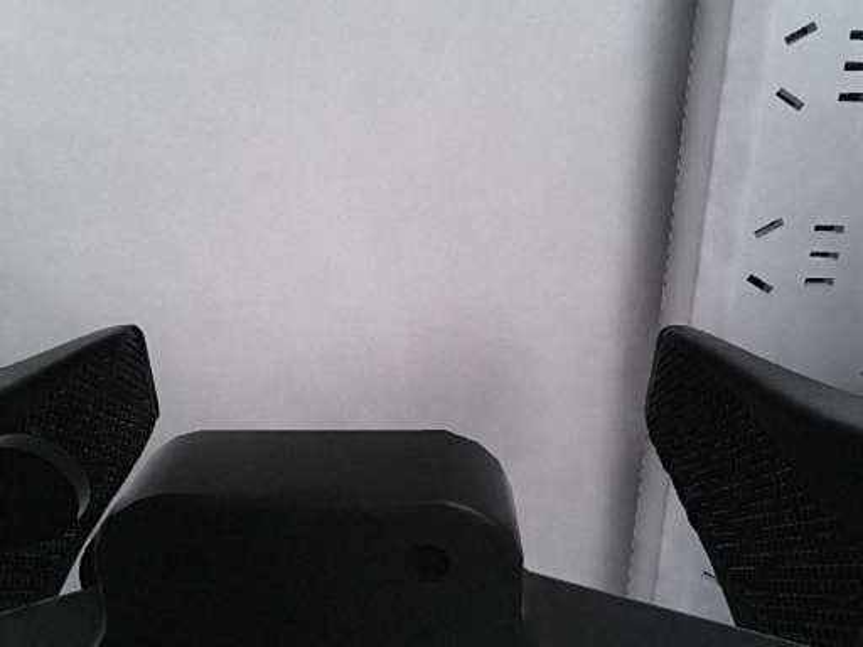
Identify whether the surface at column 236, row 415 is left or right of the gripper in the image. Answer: left
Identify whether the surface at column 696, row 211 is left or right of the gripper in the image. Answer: right
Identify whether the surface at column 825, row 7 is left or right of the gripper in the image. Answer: right
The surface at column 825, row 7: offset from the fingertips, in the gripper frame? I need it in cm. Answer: 9.0 to the right, 6.6 up, 4.0 forward
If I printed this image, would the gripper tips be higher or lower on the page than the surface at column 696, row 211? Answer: Lower
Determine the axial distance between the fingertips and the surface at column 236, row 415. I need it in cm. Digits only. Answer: 5.5
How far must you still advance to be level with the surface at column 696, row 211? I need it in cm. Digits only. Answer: 4.3
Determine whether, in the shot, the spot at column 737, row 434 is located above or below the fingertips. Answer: Below
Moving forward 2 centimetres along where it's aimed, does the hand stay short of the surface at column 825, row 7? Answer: Yep
